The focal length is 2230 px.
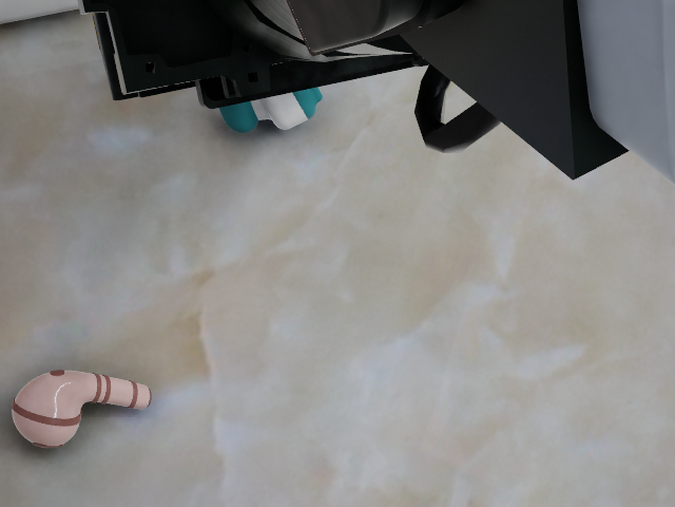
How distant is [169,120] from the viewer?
593 mm

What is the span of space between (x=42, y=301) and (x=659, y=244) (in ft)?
0.513

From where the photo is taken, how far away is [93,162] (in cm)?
58.4

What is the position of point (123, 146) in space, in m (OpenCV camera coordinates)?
(-0.056, -0.028, 0.587)

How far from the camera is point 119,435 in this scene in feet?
1.747

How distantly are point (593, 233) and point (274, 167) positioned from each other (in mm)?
85

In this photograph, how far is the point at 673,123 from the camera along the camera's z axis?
10.66 inches

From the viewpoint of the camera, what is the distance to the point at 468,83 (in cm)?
30.8

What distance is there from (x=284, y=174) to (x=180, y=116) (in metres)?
0.034

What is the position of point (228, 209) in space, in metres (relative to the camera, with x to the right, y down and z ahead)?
(-0.028, -0.011, 0.574)

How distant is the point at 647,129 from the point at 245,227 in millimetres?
301

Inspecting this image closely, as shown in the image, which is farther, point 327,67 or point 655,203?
point 655,203

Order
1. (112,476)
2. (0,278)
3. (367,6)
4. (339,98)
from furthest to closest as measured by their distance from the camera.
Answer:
(339,98)
(0,278)
(112,476)
(367,6)

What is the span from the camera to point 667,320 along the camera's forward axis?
21.74 inches

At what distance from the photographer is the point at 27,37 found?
2.006 feet

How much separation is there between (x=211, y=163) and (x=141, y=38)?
0.427 ft

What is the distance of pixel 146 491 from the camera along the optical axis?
0.523 meters

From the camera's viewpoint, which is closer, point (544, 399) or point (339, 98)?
point (544, 399)

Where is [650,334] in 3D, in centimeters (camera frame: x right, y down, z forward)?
(7.7, 2.0, 55.0)

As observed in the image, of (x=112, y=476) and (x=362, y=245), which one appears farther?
(x=362, y=245)

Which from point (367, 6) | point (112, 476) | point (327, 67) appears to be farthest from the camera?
point (112, 476)

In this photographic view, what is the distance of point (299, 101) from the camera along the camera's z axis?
578mm

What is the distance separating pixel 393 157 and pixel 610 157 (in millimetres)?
291
